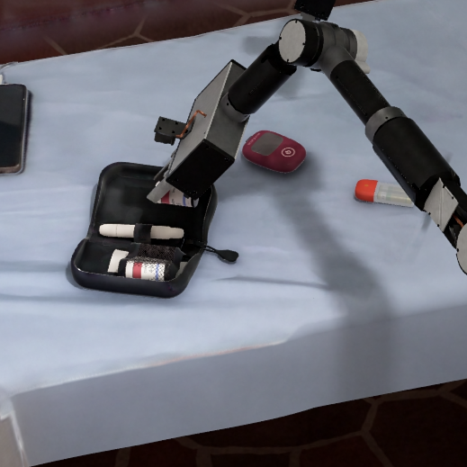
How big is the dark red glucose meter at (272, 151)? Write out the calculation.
Physical size: about 8.0 cm
Edges: (246, 140), (301, 163)
Size in the image = sqrt((301 - 246)^2 + (163 - 140)^2) = 60 px
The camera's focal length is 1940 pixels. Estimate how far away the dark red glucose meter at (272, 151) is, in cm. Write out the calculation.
Depth = focal length * physical size / size in the image = 1940 * 8.0 / 60 = 258.7 cm
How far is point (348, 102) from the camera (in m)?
2.093
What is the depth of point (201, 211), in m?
2.410
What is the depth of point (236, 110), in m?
2.206
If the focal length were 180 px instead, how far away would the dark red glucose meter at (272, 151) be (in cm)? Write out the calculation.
Depth = focal length * physical size / size in the image = 180 * 8.0 / 60 = 24.0 cm
